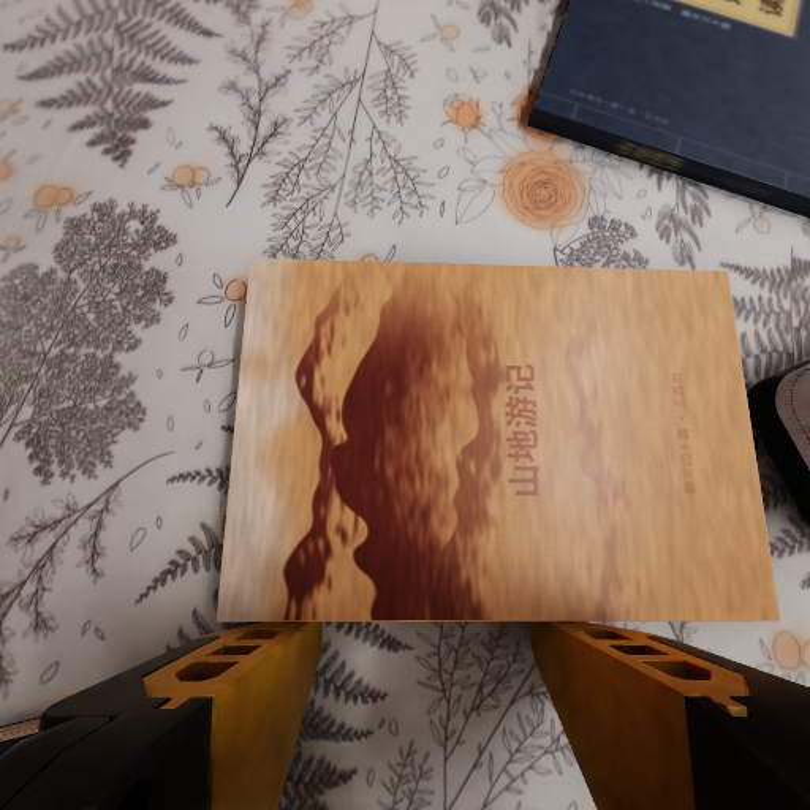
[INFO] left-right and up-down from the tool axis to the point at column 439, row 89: 0.009 metres to the right, then 0.241 metres up
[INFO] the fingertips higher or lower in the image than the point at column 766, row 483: lower
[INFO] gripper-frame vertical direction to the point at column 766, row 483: up
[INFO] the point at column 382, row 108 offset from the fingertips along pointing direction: 0.007 metres
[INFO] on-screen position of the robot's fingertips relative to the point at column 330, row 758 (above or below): above
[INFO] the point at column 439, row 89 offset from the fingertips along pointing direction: 0.008 metres
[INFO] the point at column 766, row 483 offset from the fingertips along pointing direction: 0.006 metres
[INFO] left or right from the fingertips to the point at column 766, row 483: right
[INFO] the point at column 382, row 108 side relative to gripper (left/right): left
